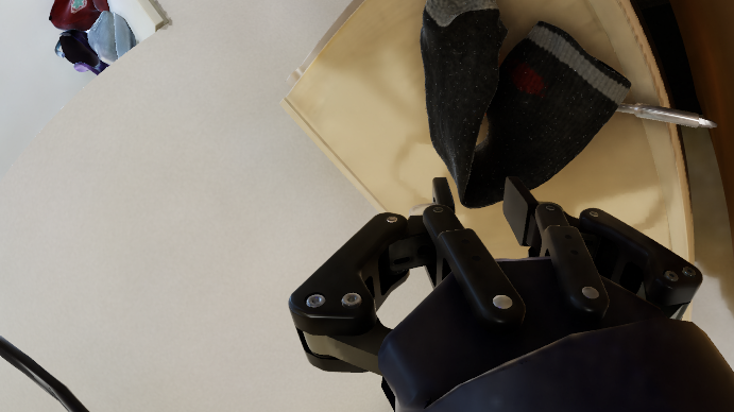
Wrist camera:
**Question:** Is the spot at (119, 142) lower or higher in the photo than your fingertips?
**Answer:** higher

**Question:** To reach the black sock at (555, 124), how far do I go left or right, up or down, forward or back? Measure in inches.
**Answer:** 2.2 right, 1.3 up, 1.3 forward

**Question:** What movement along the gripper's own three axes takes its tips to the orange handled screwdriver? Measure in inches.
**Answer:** 4.6 right, 2.1 up, 0.6 forward

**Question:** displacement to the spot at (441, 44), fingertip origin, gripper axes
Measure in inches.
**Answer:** 0.6 left, 3.1 up, 2.3 forward

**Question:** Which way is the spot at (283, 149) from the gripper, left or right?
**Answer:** left

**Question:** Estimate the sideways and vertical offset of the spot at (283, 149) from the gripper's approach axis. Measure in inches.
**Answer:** 9.6 left, 2.6 down

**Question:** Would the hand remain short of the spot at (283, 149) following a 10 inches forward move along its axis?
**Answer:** yes

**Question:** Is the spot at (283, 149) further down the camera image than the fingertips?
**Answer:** no

